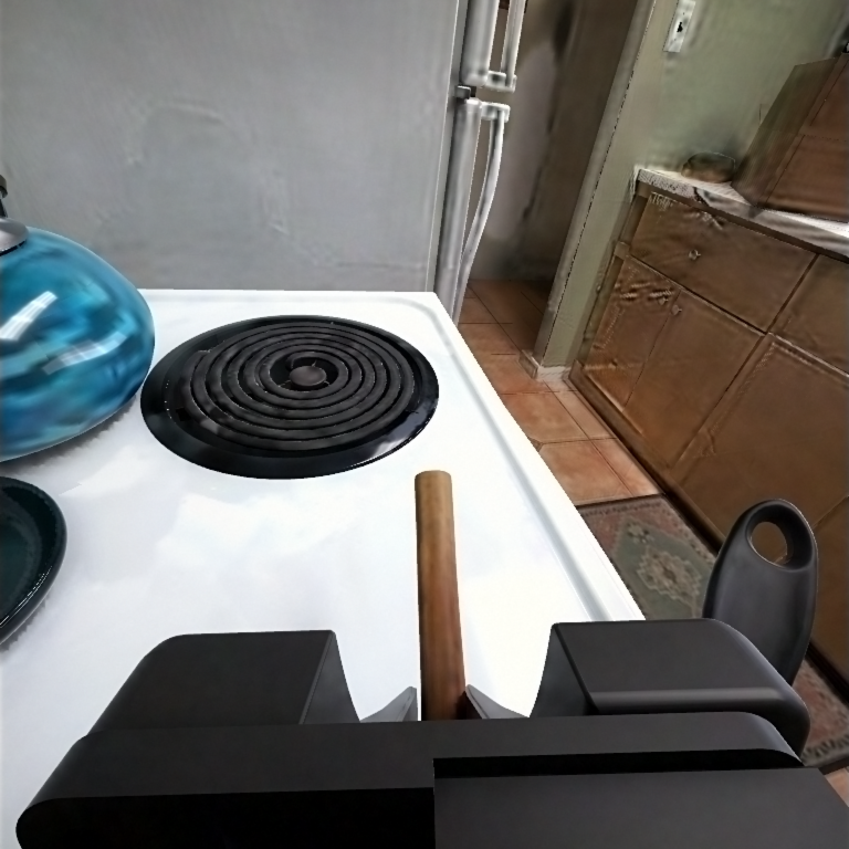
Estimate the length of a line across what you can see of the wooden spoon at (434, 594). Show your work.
Real size ≈ 1.3 cm
Edge pixels: (418, 595), (458, 594)
Size in pixels = √((458 − 418)² + (595 − 594)²) = 40 px
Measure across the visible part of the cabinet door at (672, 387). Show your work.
Real size ≈ 51.9 cm
Edge pixels: (642, 434), (724, 311)
Size in pixels = √((724 − 642)² + (434 − 311)²) = 148 px
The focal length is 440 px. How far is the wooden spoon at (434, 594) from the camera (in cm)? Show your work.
Distance = focal length × real size / size in pixels = 440 × 1.3 / 40 = 14.3 cm
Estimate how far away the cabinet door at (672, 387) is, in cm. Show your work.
Distance = focal length × real size / size in pixels = 440 × 51.9 / 148 = 154.3 cm
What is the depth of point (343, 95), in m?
0.594
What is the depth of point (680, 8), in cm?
135.0
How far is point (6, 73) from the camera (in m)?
0.507
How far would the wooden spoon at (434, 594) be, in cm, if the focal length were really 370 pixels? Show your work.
Distance = focal length × real size / size in pixels = 370 × 1.3 / 40 = 12.0 cm
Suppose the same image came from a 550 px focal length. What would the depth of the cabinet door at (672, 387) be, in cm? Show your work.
Distance = focal length × real size / size in pixels = 550 × 51.9 / 148 = 192.9 cm
